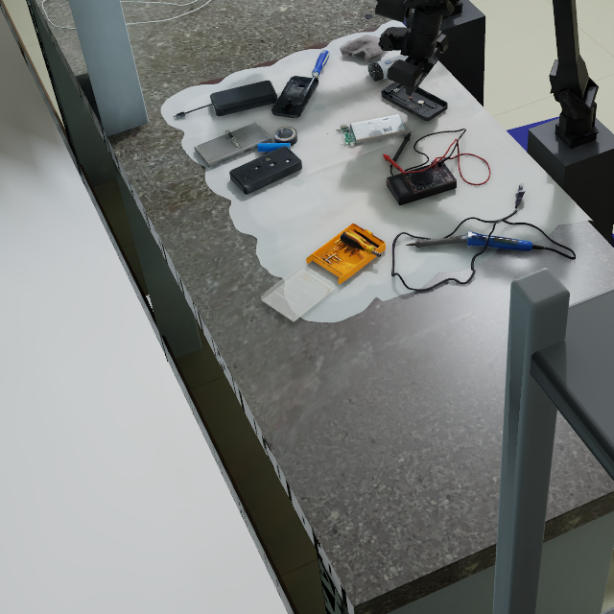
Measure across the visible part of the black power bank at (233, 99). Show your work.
Real size ≈ 22.1 cm
Endpoints: (177, 113), (275, 90)
Apparent size = √((275 − 177)² + (113 − 90)²) = 101 px
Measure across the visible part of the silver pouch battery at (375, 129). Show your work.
Real size ≈ 13.1 cm
Endpoints: (342, 136), (403, 124)
Apparent size = √((403 − 342)² + (136 − 124)²) = 62 px
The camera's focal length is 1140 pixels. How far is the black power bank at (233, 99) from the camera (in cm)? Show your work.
Depth = focal length × real size ÷ apparent size = 1140 × 22.1 ÷ 101 = 249.4 cm
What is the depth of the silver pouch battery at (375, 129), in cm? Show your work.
Depth = focal length × real size ÷ apparent size = 1140 × 13.1 ÷ 62 = 240.9 cm
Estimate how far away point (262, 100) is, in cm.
249.3
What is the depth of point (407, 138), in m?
2.367
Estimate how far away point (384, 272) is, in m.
2.114
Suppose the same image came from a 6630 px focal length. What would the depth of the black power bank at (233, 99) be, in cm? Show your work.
Depth = focal length × real size ÷ apparent size = 6630 × 22.1 ÷ 101 = 1450.7 cm
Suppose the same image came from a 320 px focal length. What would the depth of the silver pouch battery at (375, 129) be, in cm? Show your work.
Depth = focal length × real size ÷ apparent size = 320 × 13.1 ÷ 62 = 67.6 cm
